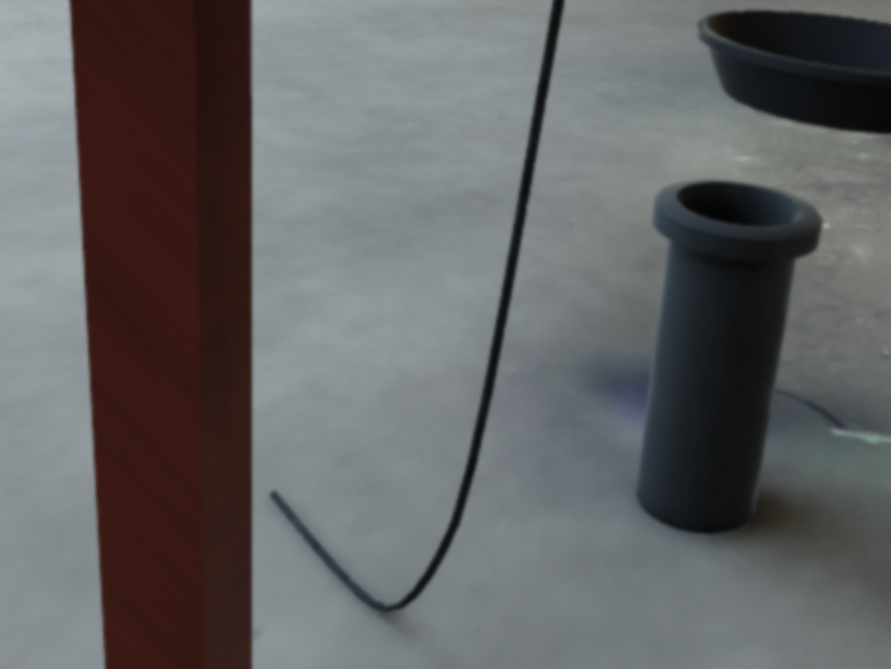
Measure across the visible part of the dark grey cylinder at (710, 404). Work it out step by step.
Physical size ≈ 27.3 cm
Opposite edges: (692, 531), (742, 180)
Size in the image = √((742 - 692)² + (531 - 180)²) = 355 px
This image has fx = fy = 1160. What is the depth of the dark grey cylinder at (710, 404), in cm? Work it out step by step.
Depth = focal length · physical size / size in the image = 1160 · 27.3 / 355 = 89.2 cm
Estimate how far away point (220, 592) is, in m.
0.59
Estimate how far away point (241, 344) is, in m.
0.57
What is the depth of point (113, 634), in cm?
59.0
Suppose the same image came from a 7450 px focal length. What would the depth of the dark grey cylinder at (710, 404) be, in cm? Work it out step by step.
Depth = focal length · physical size / size in the image = 7450 · 27.3 / 355 = 572.9 cm
